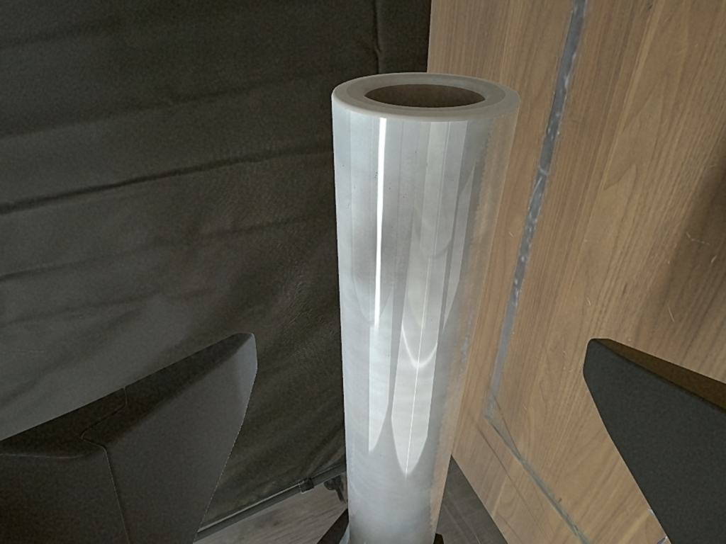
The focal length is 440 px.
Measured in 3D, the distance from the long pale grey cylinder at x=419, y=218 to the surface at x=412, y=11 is 62 cm.
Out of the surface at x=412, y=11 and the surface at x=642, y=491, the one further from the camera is the surface at x=412, y=11.
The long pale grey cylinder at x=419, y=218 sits 10 cm from the camera.
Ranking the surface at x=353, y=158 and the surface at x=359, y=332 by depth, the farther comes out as the surface at x=359, y=332.
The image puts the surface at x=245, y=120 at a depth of 59 cm.
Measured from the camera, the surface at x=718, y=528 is 7 cm away.
